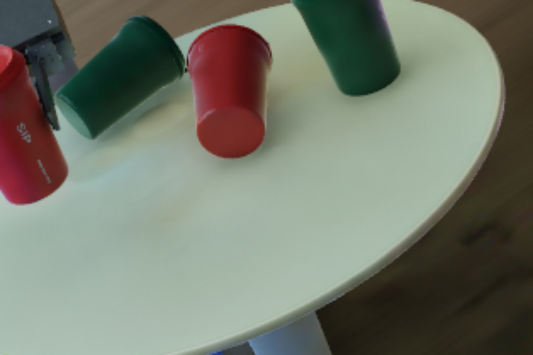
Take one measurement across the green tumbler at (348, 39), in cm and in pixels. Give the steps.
Actual size ≈ 7.2 cm
Edge pixels: (319, 52), (388, 23)
Size in the image = √((388 - 319)² + (52 - 23)²) = 75 px
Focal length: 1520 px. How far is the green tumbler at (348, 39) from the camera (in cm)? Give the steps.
Depth = focal length × actual size / size in the image = 1520 × 7.2 / 75 = 145.9 cm
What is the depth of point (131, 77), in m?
1.650
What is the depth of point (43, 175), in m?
1.405
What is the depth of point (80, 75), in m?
1.660
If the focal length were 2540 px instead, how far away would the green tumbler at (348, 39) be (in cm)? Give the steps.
Depth = focal length × actual size / size in the image = 2540 × 7.2 / 75 = 243.8 cm
